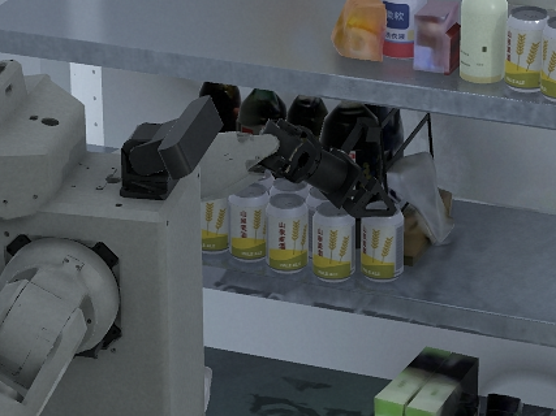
- How far does the beer can @ (388, 241) lie from the point of view of this shot, in feet?
- approx. 13 feet
- I need the actual distance from pixel (90, 378) to pixel (331, 156), not the on-screen one. Report lengths in feet.
- approx. 2 feet
- From this vantage point, how far off is pixel (513, 229), in feet?
- approx. 13 feet
- Looking at this photo, would you say pixel (331, 156) is nearer to the camera than pixel (3, 96)? (yes/no)
- no
- What depth would a depth sensor at the camera report for pixel (21, 200), in feet?
- approx. 10 feet
- What's the depth of pixel (116, 316) in this frame, in feet?
- approx. 11 feet
- For this image, determine the depth of pixel (278, 204). Report lengths in feet.
- approx. 13 feet
